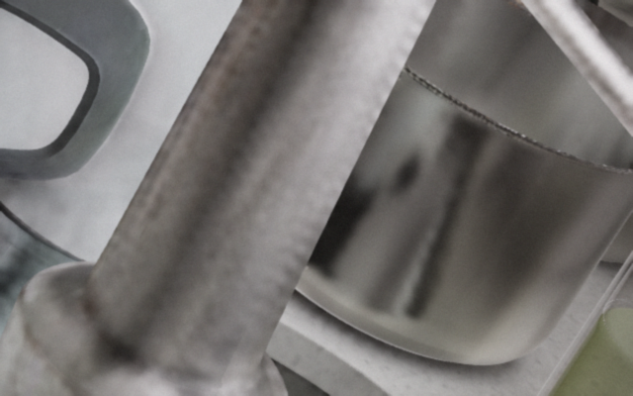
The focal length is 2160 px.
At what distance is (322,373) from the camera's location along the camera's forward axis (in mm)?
837

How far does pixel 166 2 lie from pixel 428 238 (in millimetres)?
232

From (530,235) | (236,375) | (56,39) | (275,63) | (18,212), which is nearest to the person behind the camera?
(275,63)

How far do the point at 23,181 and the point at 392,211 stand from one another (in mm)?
207

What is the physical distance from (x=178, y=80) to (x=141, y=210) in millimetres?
274

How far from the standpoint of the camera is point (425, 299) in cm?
83.6

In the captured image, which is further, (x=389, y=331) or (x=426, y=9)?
(x=389, y=331)

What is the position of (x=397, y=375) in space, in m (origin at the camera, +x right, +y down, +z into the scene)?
(0.032, 0.069, 0.843)

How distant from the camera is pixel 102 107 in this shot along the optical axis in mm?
619

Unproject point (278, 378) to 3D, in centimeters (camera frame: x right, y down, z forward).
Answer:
(-0.7, 3.2, 38.7)

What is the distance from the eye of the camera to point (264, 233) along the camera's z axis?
0.353m

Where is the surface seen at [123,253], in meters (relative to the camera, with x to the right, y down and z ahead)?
(-0.033, 0.009, 0.363)

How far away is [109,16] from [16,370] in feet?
0.840

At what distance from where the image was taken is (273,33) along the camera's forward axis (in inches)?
13.44

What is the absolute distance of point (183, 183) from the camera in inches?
13.90

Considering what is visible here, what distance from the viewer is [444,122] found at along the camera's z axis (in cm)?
80.7

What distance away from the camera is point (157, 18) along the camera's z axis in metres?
0.623

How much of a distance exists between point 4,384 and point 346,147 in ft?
0.241

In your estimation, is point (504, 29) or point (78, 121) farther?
point (504, 29)

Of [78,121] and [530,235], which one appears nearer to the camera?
[78,121]

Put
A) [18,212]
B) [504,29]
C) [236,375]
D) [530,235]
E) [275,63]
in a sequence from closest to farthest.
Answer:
1. [275,63]
2. [236,375]
3. [18,212]
4. [530,235]
5. [504,29]

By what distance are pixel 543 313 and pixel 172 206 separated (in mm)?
525

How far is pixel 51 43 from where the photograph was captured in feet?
1.972
